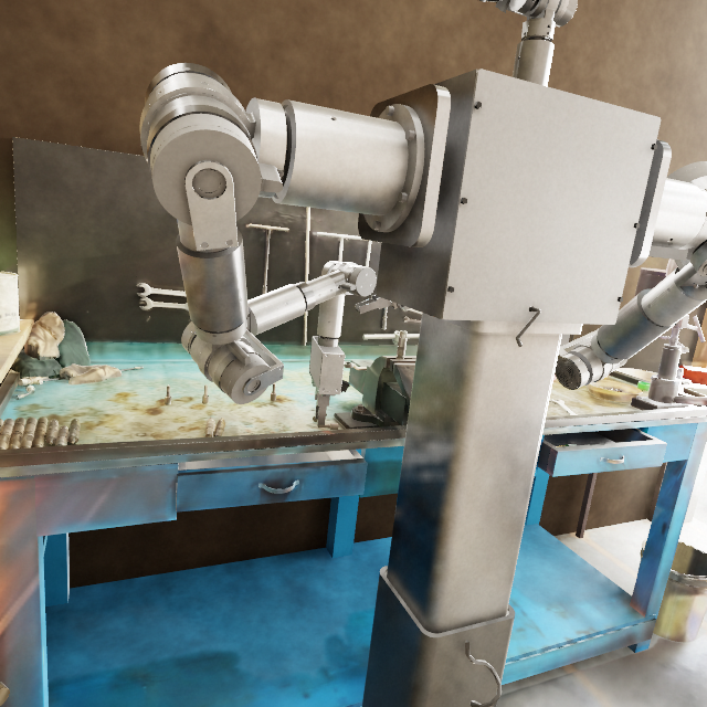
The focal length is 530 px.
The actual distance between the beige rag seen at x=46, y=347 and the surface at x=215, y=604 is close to 0.88 m.
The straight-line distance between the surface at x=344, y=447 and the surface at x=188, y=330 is 0.42 m.
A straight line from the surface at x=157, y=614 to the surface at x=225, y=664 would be 0.27 m long.
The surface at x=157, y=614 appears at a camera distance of 1.51 m.
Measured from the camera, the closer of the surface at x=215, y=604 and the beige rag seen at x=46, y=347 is the beige rag seen at x=46, y=347.
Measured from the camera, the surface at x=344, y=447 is 1.09 m away.
